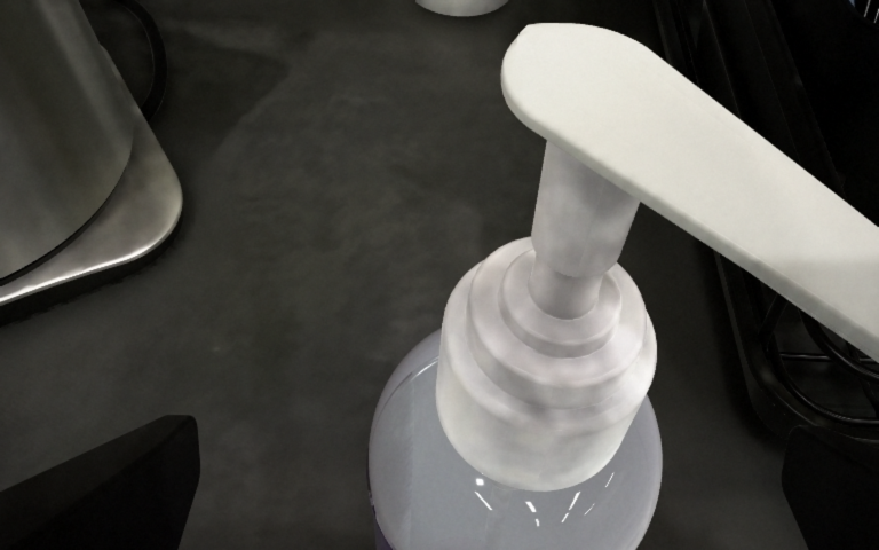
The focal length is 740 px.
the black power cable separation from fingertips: 0.306 m
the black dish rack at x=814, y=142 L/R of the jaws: Right
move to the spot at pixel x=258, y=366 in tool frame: 0.075 m left, 0.059 m down, 0.164 m forward
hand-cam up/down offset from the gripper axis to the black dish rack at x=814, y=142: 0.034 m up
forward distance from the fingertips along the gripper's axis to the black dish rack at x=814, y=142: 0.089 m
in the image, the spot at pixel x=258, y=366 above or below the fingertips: Above
